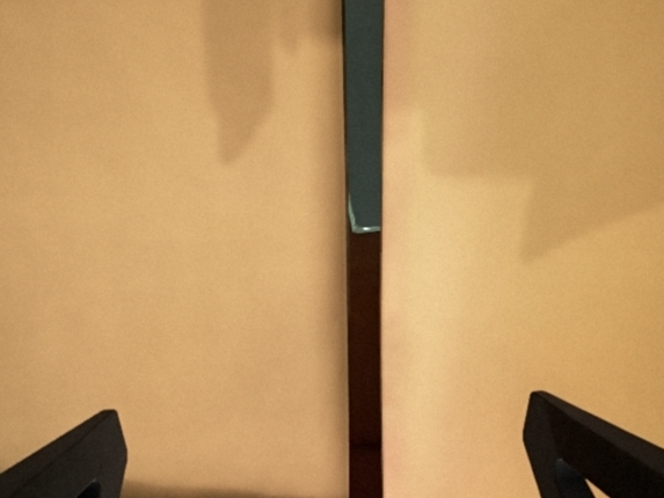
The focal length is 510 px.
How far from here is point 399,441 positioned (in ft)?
0.515

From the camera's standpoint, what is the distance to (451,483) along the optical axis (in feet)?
0.526

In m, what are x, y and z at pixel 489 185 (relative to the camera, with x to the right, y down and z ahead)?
(0.042, -0.016, 0.141)

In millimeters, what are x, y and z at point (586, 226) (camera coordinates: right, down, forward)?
(69, -5, 143)

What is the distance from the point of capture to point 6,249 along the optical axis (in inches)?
7.08

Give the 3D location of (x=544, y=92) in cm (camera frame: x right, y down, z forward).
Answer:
(5.4, -3.9, 13.6)

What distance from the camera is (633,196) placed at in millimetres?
141

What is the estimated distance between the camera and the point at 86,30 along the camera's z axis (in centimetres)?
16.0

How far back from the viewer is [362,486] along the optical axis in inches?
18.23

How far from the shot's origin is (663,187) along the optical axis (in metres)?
0.141

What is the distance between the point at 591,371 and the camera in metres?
0.152

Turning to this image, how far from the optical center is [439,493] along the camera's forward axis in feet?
0.529

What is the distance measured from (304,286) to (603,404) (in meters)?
0.098
